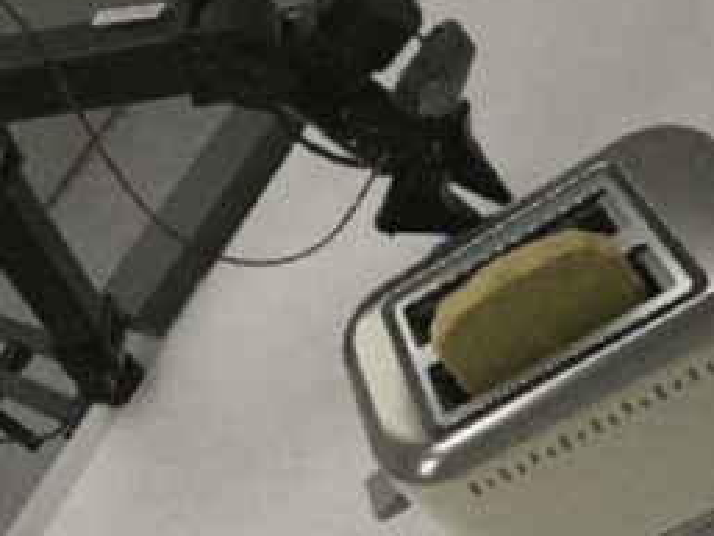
Query: Please compare pixel (143, 465) and pixel (298, 195) and say which is nearer to the camera. Return JSON.
Result: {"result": "pixel (143, 465)"}
Query: Tell me whether pixel (187, 317) is closer to the camera than pixel (448, 479). Return JSON.
Result: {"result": false}
Query: how far away is pixel (298, 195) from pixel (31, 337)
Report lengths in inches. Return JSON.
Result: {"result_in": 18.9}
Query: Any idea how far pixel (143, 465) is from pixel (187, 317) in inches? Return JSON.
Result: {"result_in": 7.1}
Query: How far into the scene is pixel (229, 26), counting from the camera in inches? Return JSON.
Result: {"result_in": 25.3}
Query: Can you see whether pixel (31, 337) or pixel (165, 426) is farther from the camera? Return JSON.
Result: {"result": "pixel (31, 337)"}
